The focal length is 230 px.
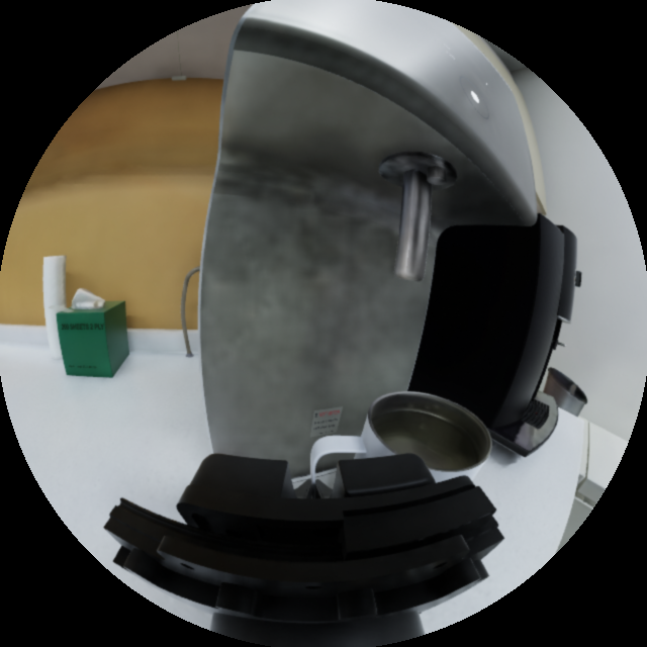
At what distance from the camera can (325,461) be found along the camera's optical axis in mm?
181

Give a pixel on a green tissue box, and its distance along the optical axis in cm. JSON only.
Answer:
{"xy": [91, 319], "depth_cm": 22.7}

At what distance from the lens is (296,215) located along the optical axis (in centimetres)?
11.9

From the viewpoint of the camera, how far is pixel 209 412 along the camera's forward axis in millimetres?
126

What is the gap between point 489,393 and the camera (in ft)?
0.760

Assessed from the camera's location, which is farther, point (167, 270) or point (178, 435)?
point (167, 270)

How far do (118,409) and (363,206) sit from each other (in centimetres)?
37.3

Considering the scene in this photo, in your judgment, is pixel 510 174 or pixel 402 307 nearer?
pixel 510 174

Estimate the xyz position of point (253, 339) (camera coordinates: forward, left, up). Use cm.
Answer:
(12.8, 4.1, -0.9)

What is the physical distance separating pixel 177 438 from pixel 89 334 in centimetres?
24.7

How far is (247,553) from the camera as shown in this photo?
2.3cm

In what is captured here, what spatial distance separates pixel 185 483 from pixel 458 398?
35.4 cm

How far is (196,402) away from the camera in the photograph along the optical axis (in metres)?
0.279

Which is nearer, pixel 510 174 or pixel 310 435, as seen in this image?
pixel 510 174

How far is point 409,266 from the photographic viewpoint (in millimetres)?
87

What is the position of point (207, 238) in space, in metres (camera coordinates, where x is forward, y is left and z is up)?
(0.102, 0.061, 0.045)

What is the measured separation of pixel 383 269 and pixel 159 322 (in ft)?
1.561

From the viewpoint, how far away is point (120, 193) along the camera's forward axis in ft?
0.940
